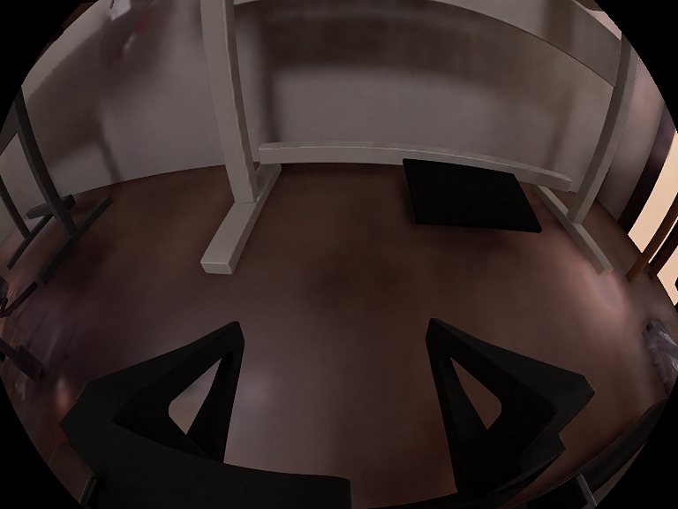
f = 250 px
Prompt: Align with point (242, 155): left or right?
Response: Left.

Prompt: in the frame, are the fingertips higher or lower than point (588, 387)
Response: Higher.

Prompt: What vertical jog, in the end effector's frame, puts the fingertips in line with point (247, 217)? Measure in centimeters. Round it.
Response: 5 centimeters down.

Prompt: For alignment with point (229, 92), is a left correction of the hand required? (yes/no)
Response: Yes.

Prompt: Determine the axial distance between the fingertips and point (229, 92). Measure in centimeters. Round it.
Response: 34 centimeters.

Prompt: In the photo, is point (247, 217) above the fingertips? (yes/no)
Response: Yes.

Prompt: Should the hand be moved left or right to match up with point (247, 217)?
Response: Left.

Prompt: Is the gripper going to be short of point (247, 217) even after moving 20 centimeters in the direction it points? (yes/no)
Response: Yes.

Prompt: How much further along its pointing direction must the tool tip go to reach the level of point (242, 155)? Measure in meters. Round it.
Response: 0.39 meters.

